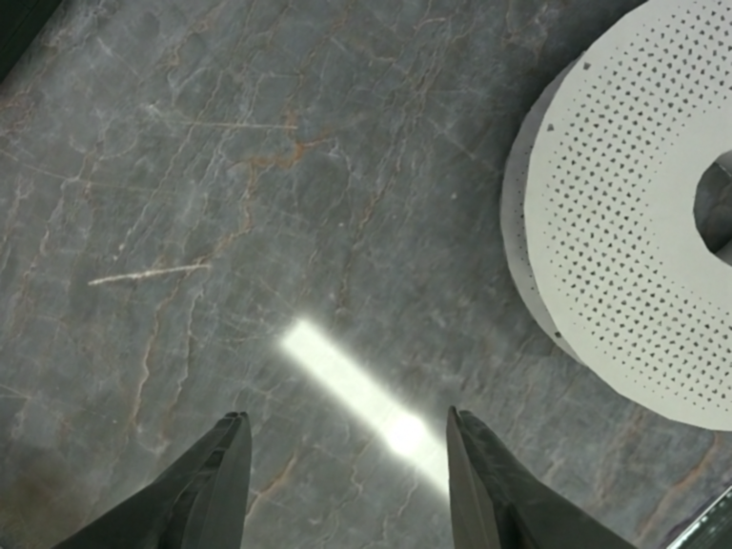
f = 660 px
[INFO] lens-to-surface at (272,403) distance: 36.9 cm
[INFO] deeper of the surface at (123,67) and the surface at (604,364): the surface at (123,67)
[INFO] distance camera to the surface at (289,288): 36.3 cm
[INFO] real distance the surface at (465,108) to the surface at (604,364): 15.1 cm
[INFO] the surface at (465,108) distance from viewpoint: 35.2 cm
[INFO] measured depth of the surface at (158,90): 35.7 cm
